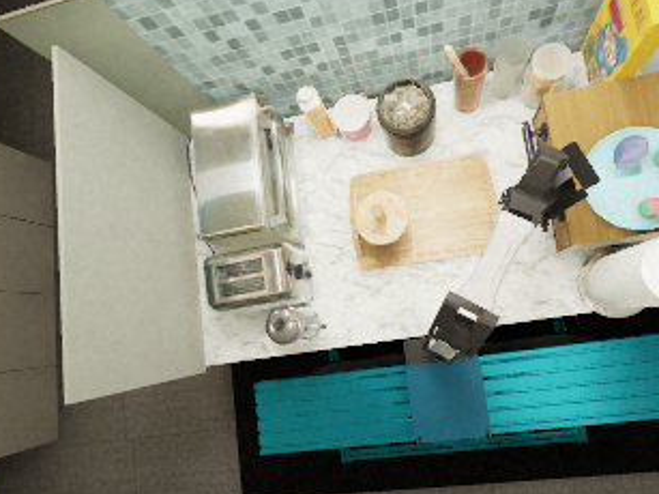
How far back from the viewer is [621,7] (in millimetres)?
773

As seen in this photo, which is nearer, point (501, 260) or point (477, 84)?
point (501, 260)

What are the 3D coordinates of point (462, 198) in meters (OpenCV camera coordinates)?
(0.394, -0.135, 0.992)

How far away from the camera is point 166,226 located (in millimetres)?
1159

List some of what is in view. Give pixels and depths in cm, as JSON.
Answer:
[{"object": "light blue plate", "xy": [642, 179], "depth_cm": 76.0}, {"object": "yellow cereal box", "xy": [636, 11], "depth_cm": 72.1}, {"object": "dark round pot", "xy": [406, 142], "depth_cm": 100.4}, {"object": "round wooden lid", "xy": [389, 218], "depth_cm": 93.8}, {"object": "silver toaster oven", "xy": [262, 211], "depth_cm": 96.8}, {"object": "paper towel roll", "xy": [647, 280], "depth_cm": 59.2}]

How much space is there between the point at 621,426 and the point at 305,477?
57.47 inches

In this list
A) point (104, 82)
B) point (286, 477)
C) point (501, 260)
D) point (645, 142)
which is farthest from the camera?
point (286, 477)

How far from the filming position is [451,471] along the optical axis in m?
1.46

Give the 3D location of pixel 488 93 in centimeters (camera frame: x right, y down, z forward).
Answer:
(48.7, -45.5, 104.8)

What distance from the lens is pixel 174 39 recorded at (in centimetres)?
95.9

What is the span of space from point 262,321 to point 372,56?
82.8 centimetres

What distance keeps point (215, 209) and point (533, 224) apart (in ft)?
2.56

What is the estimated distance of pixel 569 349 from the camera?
0.90 meters

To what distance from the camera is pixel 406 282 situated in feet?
3.33

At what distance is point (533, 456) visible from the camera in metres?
1.36

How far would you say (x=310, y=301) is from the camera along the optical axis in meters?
1.10

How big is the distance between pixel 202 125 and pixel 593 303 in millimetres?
1159

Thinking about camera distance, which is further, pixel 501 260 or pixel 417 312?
pixel 417 312
